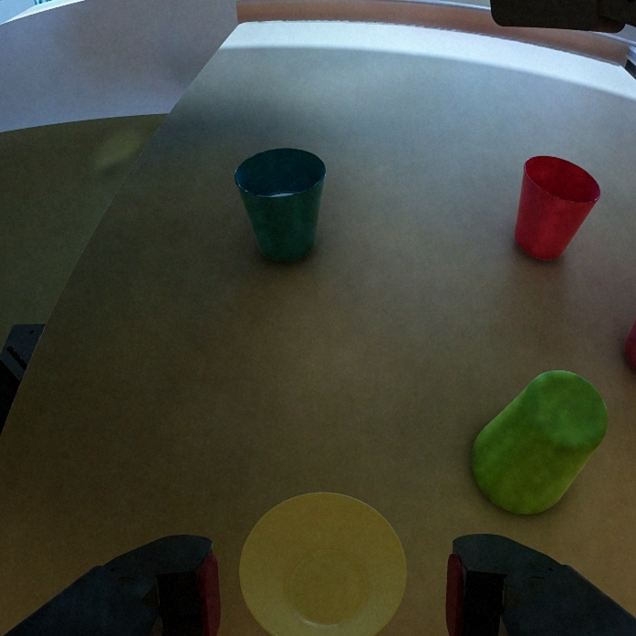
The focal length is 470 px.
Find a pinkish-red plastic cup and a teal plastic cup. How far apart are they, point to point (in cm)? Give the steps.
Pinkish-red plastic cup: pixel (564, 184), depth: about 41.5 cm
Teal plastic cup: pixel (290, 212), depth: about 36.6 cm
Offset across the image: about 26.8 cm
Depth offset = 41.5 - 36.6 = 4.9 cm
Total distance = sqrt(offset across the image^2 + depth offset^2) = sqrt(26.8^2 + 4.9^2) = 27.2 cm
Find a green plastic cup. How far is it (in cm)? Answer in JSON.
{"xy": [572, 415], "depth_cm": 24.2}
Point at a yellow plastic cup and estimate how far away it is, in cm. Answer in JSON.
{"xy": [306, 584], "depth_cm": 26.4}
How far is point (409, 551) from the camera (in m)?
0.279
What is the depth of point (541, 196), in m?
0.371
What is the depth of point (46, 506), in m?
0.286
